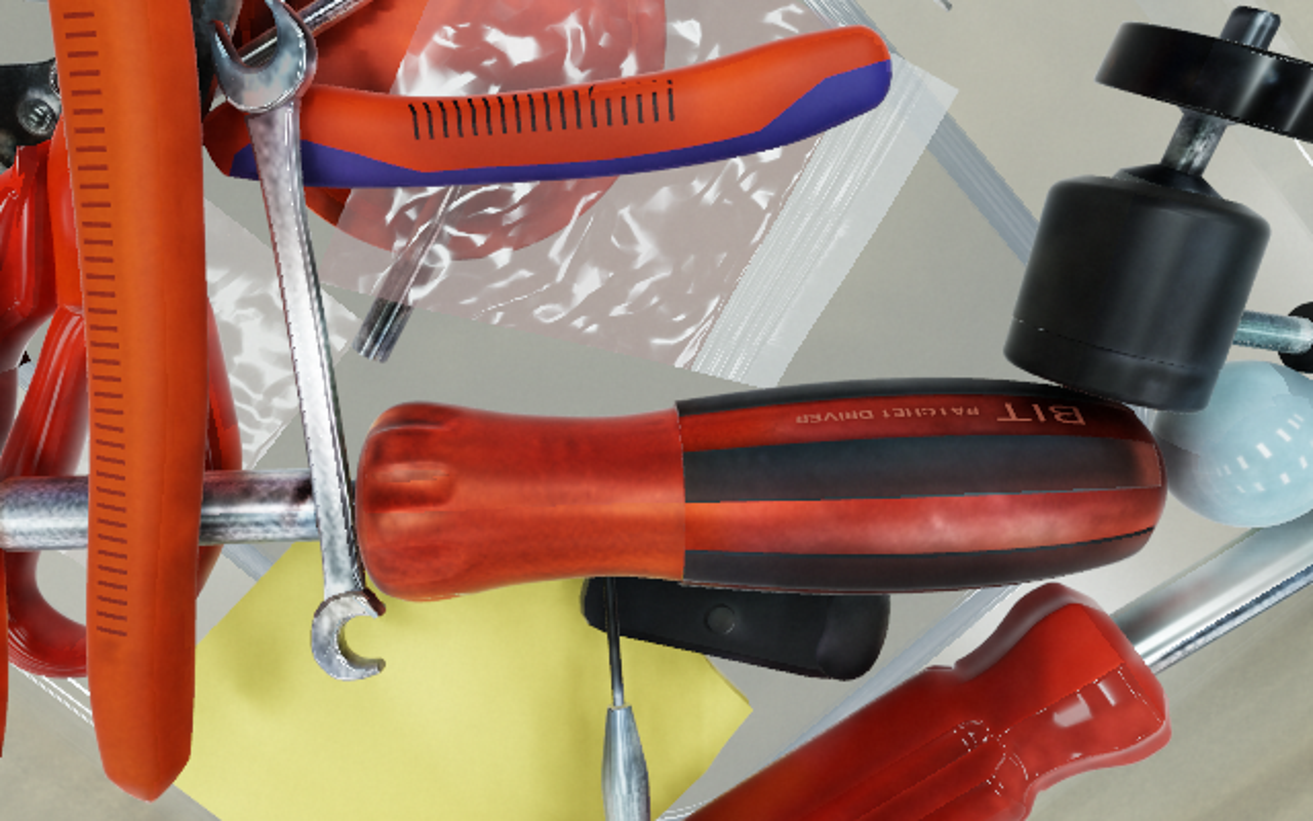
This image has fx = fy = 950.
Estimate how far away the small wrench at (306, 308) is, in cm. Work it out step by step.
Real size ≈ 8.1 cm
Opposite edges: (265, 63), (369, 677)
Apparent size = √((369 - 265)² + (677 - 63)²) = 623 px
Depth = focal length × real size / apparent size = 950 × 8.1 / 623 = 12.4 cm
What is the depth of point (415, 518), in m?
0.120
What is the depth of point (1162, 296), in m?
0.118
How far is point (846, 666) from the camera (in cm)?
15.2
